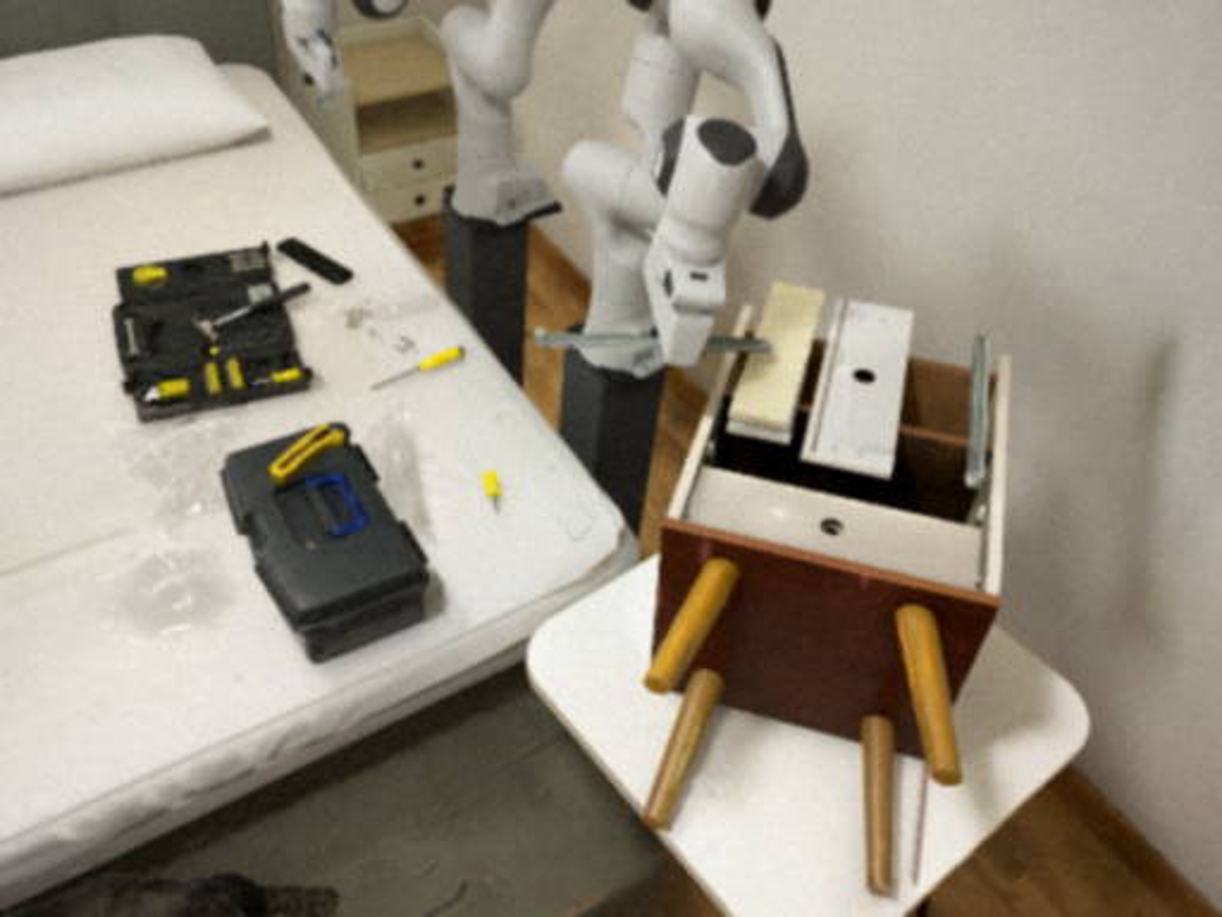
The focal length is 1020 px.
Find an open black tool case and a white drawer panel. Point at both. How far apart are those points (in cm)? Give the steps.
Open black tool case: at (175, 306), depth ≈ 200.4 cm
White drawer panel: at (850, 431), depth ≈ 129.7 cm
Offset across the image ≈ 118.5 cm
Depth offset = 200.4 - 129.7 = 70.7 cm
Total distance = √(offset across the image² + depth offset²) = √(118.5² + 70.7²) = 138.0 cm
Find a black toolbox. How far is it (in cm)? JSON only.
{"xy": [375, 593], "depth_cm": 145.3}
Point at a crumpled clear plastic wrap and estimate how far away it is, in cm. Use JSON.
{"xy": [189, 459], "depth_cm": 173.9}
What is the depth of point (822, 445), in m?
1.276
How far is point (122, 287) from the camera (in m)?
2.031
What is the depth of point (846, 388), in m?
1.358
